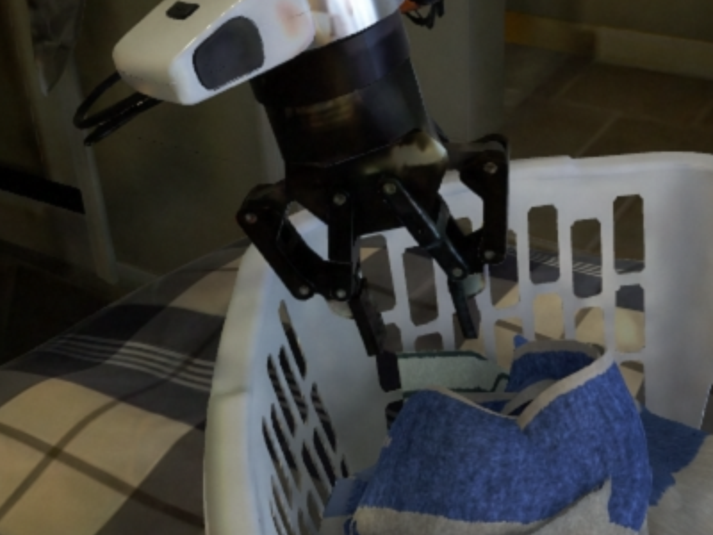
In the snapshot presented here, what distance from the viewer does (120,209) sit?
2309 mm

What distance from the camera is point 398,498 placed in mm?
606

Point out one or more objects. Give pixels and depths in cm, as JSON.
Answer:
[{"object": "white laundry basket", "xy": [704, 243], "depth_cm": 81.1}]

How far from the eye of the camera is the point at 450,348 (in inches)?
33.43

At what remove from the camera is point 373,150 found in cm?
49.7

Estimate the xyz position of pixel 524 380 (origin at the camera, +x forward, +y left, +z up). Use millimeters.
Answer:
(701, -109, -73)

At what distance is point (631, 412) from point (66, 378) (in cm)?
55.8

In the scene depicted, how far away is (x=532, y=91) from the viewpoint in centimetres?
227.8

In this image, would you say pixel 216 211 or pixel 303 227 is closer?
pixel 303 227

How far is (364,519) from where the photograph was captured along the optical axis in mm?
623

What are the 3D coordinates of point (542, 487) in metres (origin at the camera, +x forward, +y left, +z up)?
(0.587, -0.101, -0.120)

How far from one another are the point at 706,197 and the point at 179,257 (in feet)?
5.276

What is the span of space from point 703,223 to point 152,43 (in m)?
0.498

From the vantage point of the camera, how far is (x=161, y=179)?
2193 mm

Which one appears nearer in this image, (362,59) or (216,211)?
(362,59)

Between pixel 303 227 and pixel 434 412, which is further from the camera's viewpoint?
pixel 303 227

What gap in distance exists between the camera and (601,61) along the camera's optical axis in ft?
7.900

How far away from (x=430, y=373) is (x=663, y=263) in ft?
0.658
